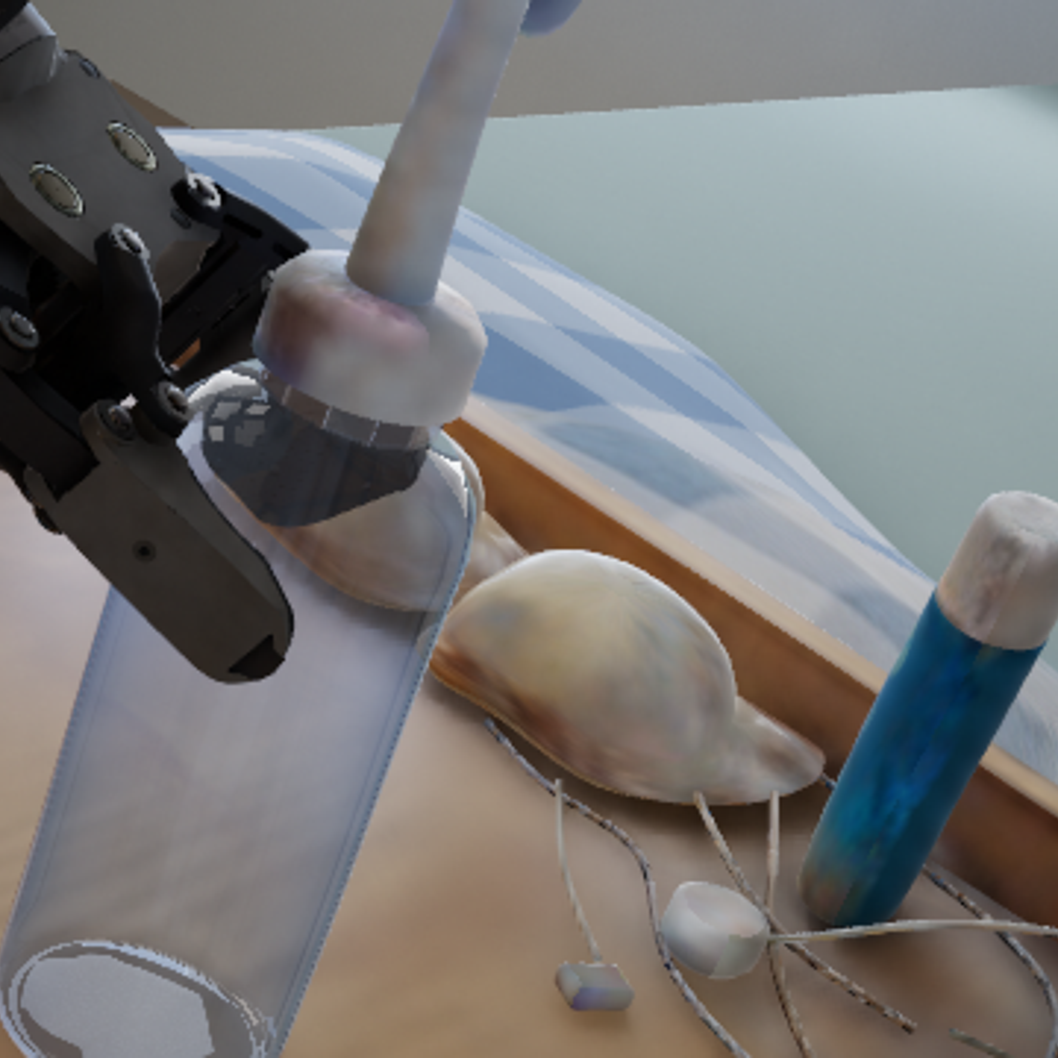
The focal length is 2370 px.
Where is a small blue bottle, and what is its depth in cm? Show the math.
Position in the image: (894, 794)
Edge pixels: (858, 736), (960, 793)
Span in pixels = sqrt((960 - 858)^2 + (793 - 736)^2) = 117 px
Actual span ≈ 3.1 cm
Depth = focal length * actual span / span in pixels = 2370 * 3.1 / 117 = 62.8 cm
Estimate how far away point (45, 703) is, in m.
0.628
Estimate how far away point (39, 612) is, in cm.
66.9
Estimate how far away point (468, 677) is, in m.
0.697
